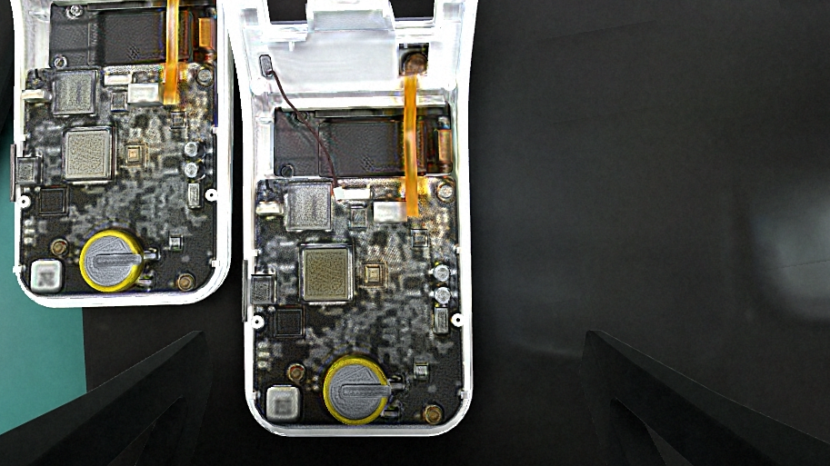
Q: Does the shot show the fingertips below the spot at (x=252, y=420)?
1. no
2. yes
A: 1
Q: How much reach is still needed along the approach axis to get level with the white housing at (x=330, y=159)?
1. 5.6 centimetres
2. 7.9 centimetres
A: 1
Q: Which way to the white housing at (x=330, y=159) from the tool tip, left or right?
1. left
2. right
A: 1
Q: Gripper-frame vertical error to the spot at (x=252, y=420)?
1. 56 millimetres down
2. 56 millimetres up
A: 1
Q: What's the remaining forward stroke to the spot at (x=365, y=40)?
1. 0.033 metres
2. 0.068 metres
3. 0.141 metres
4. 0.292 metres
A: 2
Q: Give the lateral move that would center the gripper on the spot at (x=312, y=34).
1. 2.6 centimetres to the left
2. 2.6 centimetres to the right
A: 1
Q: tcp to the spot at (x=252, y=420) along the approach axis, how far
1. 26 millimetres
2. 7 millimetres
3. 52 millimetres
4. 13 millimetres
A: 1
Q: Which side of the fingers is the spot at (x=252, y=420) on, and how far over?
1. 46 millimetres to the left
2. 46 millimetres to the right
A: 1
